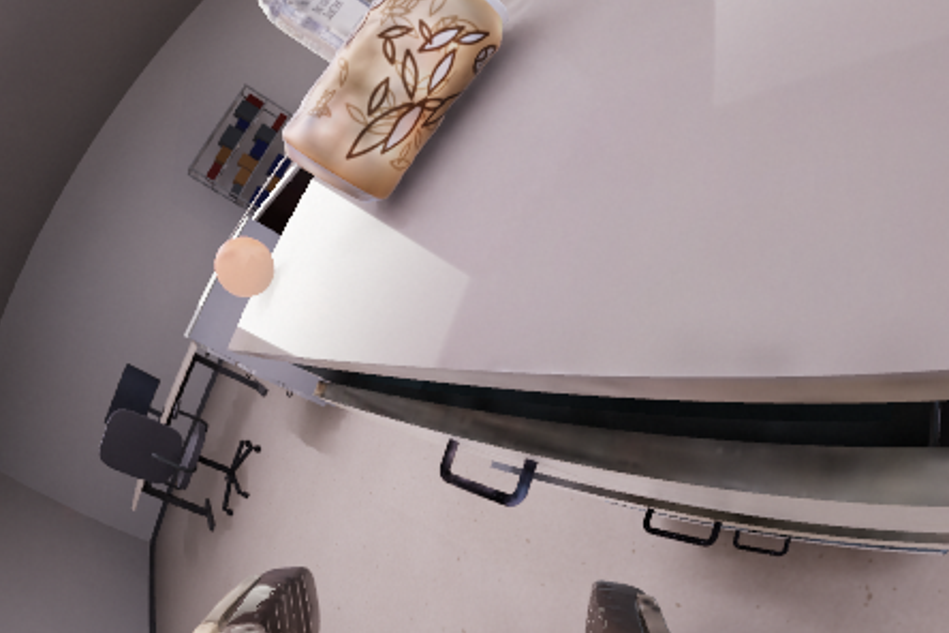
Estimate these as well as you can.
From the fingertips, how would one move along the gripper's axes to arrive at the spot at (268, 274) (mm)? Reply in plain English.

The move is 180 millimeters to the left, 111 millimeters up and 285 millimeters forward.

On which side, left or right, of the fingers is the gold drink can? Reply in plain English.

The gold drink can? left.

Is the clear plastic bottle seen at (323, 3) right of the gripper or left of it? Reply in plain English.

Should be left.

How far must you still advance to be level with the orange seen at (238, 266) (mm)? Reply in plain English.

262 millimeters or so.

For the clear plastic bottle seen at (323, 3), give the up-or-down offset from the gripper's boresight in the wrist image. Measure in mm. Reply in plain English.

Go 350 millimeters up.

